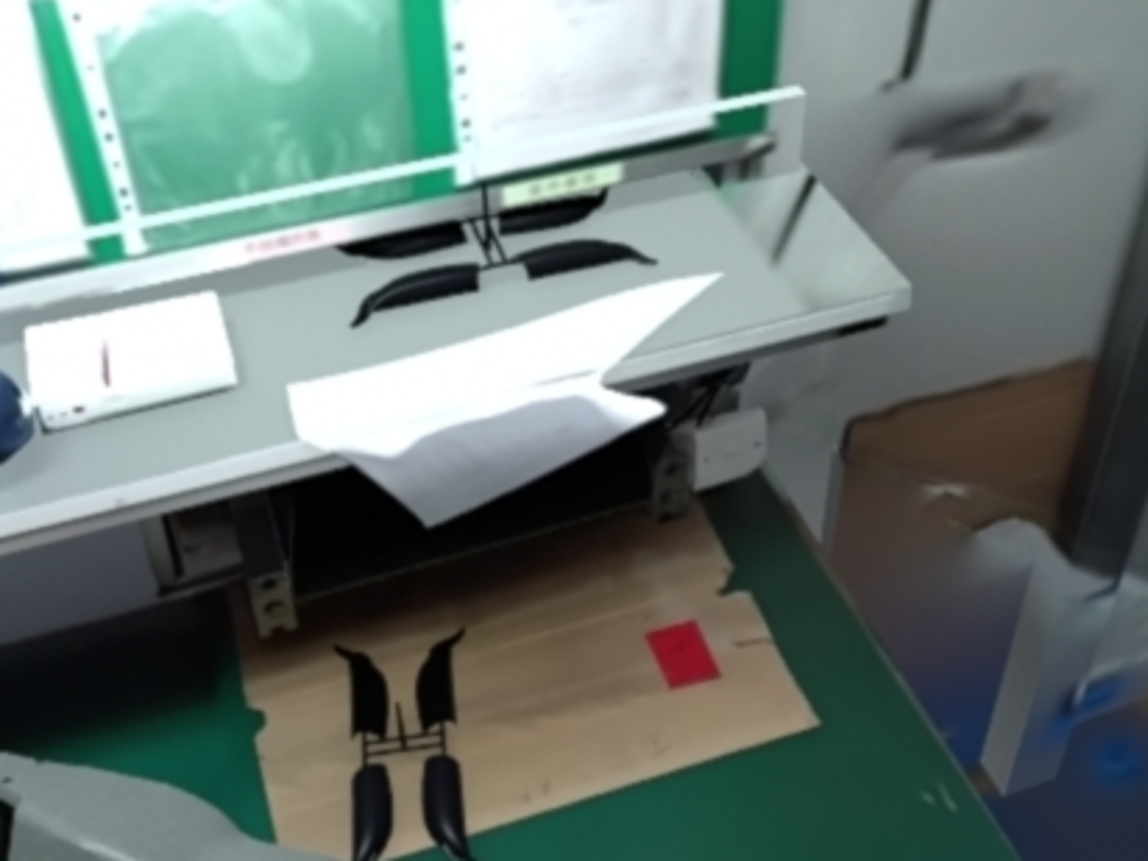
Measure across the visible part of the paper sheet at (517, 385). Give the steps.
Physical size ≈ 11.5 cm
Edge pixels: (502, 331), (542, 473)
Size in the image = √((542 - 502)² + (473 - 331)²) = 148 px
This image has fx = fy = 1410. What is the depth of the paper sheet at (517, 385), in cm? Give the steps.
Depth = focal length · physical size / size in the image = 1410 · 11.5 / 148 = 109.6 cm
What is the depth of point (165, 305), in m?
1.10
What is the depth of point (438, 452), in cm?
105.3
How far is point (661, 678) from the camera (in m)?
1.34
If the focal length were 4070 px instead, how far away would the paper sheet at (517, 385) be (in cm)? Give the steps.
Depth = focal length · physical size / size in the image = 4070 · 11.5 / 148 = 316.2 cm
